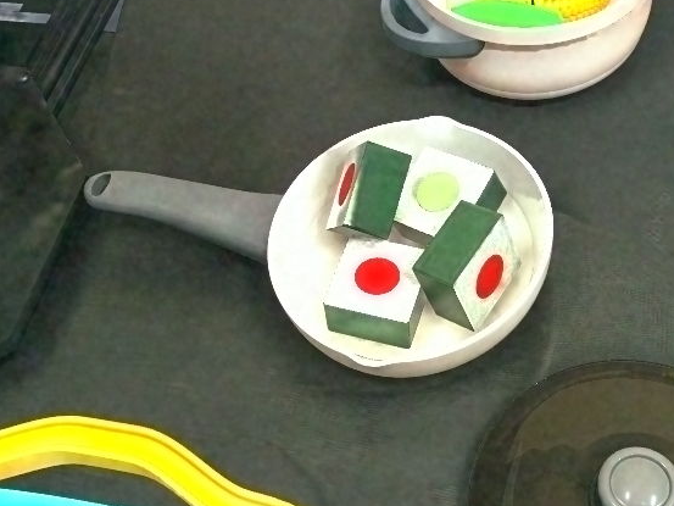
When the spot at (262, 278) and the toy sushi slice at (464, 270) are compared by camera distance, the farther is the spot at (262, 278).
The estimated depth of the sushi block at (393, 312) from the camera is three hundred eighty-two millimetres.
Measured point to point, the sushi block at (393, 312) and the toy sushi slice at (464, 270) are thirty-four millimetres apart.
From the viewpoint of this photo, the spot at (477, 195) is three hundred ninety-eight millimetres away.
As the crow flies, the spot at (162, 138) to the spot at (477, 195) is one hundred seventy-three millimetres.
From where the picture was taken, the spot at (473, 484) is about three hundred fifty-six millimetres away.
